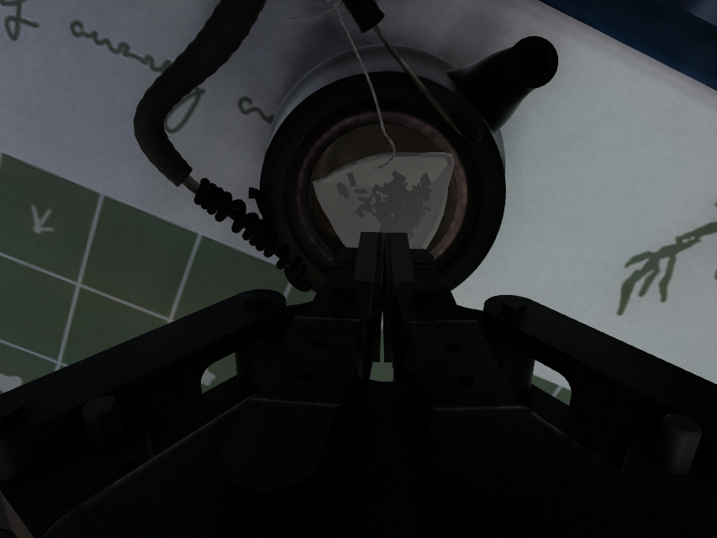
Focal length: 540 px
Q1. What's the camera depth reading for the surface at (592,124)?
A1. 22.3 centimetres.

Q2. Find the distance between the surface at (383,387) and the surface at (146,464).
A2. 3.7 centimetres.

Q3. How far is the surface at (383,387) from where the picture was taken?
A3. 8.7 centimetres.

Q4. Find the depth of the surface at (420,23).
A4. 21.1 centimetres.

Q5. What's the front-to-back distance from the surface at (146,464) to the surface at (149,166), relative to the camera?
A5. 16.6 centimetres.

